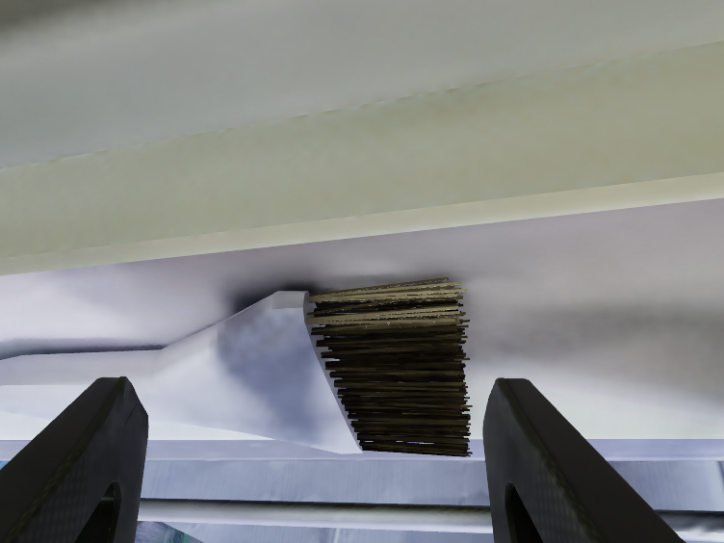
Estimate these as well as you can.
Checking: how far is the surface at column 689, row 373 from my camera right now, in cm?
~13.5 centimetres
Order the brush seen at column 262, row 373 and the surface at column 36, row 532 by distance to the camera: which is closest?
the surface at column 36, row 532
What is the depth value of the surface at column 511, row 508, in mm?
~86 millimetres
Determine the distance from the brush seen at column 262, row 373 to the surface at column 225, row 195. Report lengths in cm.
~7.2 centimetres
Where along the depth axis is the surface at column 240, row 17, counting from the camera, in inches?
~2.1 inches
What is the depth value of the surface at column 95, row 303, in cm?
~13.2 centimetres
